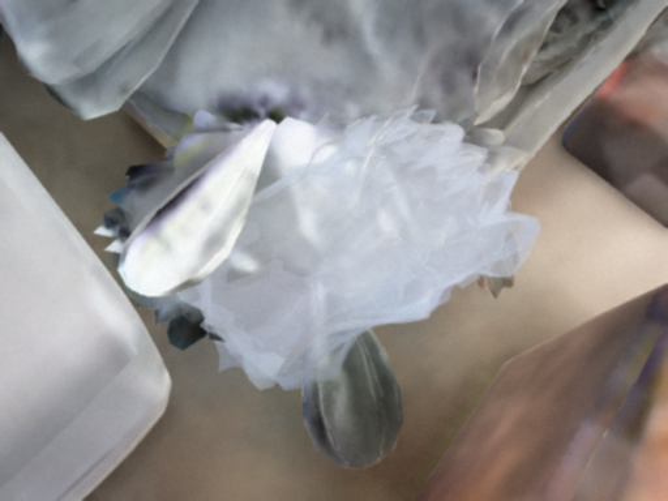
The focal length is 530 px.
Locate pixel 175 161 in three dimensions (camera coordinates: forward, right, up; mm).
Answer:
(193, -58, 33)

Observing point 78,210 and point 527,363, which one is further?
point 78,210

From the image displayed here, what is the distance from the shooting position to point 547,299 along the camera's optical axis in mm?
317

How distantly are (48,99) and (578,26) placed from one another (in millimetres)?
333

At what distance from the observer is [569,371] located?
0.641 feet

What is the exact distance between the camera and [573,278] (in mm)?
327

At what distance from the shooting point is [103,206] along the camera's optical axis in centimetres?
29.2

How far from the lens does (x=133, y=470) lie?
238 millimetres

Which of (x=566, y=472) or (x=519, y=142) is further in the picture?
(x=519, y=142)

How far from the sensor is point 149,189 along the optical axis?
0.190 metres

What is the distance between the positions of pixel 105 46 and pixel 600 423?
17.8cm

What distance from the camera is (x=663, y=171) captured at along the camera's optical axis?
1.088 ft

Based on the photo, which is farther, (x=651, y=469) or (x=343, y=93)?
(x=343, y=93)

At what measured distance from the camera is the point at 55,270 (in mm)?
126

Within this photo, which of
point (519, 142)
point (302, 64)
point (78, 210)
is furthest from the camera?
point (78, 210)

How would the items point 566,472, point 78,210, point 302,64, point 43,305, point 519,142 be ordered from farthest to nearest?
point 78,210 → point 519,142 → point 302,64 → point 566,472 → point 43,305

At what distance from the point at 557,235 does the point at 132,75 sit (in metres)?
0.276

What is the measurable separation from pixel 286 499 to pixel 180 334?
11.2 centimetres

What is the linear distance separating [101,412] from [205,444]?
0.379 feet

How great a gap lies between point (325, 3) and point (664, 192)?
278 mm

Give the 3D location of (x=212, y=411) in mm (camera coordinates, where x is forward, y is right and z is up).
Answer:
(255, -59, -78)

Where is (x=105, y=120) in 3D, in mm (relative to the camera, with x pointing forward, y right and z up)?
(317, -138, 78)

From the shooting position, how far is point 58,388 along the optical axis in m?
0.127
